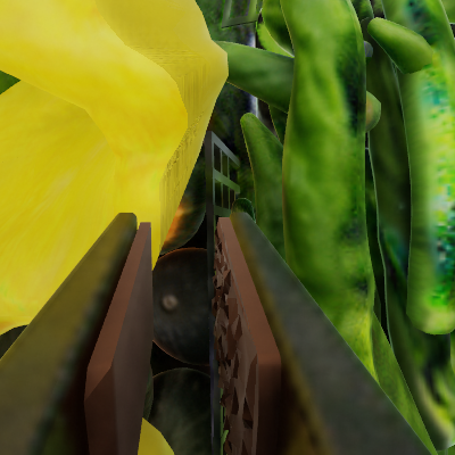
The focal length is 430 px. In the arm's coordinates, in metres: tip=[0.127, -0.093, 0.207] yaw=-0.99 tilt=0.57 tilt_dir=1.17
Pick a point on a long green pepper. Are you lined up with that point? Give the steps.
Long green pepper: at (428, 297)
Going straight down, the gripper lands at: (281, 293)
Gap right in the image ≈ 0.064 m
Gap up in the image ≈ -0.003 m
Image right, in the arm's axes = (cos(yaw), sin(yaw)) = (cos(-0.99), sin(-0.99)) = (0.549, -0.836)
Image up, in the arm's axes = (-sin(yaw), cos(yaw)) = (0.836, 0.549)
Move = gap right × image right + gap up × image up = 0.064 × (0.549, -0.836) + (-0.003) × (0.836, 0.549) = (0.033, -0.055) m
Target = tip + move = (0.127, -0.093) + (0.033, -0.055) = (0.160, -0.148) m
Length of the move = √(0.033² + (-0.055)²) = 0.064 m
Lined up (within 0.02 m)? 0.064 ≥ 0.02, so no
